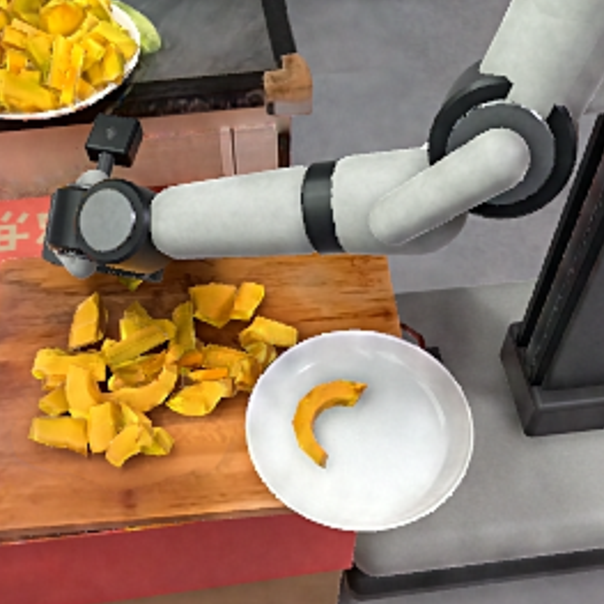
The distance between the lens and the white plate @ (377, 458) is 0.8 m.
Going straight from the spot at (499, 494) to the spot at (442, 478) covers 0.5 m.
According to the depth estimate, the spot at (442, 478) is 0.7 m from the camera.
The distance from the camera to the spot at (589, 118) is 2.0 m.
